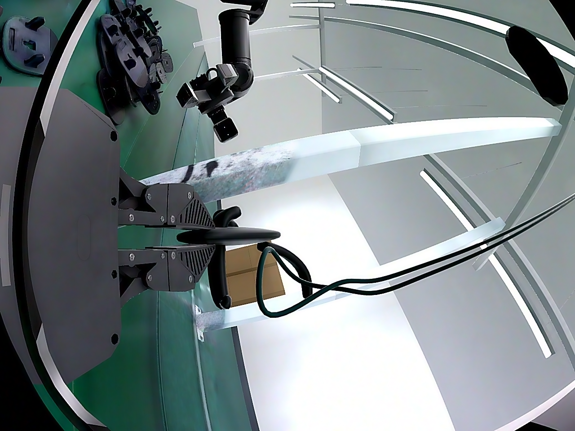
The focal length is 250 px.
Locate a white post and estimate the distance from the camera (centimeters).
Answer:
(207,177), 29.1 centimeters

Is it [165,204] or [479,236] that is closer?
[165,204]

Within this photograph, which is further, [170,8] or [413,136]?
[170,8]

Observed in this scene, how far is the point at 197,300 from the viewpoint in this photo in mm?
708

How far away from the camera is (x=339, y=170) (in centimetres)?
33.7

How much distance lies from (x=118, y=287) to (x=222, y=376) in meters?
0.80

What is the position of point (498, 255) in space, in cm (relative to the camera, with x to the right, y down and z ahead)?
(96.5, 18.1, 85.2)

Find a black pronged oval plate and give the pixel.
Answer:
(232,234)

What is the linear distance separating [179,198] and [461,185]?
1282 millimetres

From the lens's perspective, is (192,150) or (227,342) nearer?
(227,342)

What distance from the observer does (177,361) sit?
43.2 centimetres

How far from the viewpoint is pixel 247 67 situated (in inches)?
20.53

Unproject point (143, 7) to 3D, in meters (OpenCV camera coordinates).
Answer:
(-0.498, -0.720, 0.553)

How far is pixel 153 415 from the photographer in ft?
0.89

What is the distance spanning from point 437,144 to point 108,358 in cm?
58.6

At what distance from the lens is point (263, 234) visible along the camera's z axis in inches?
9.46

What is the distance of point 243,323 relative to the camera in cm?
65.2

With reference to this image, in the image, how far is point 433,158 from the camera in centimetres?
118.7

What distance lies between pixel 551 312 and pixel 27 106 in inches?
50.15
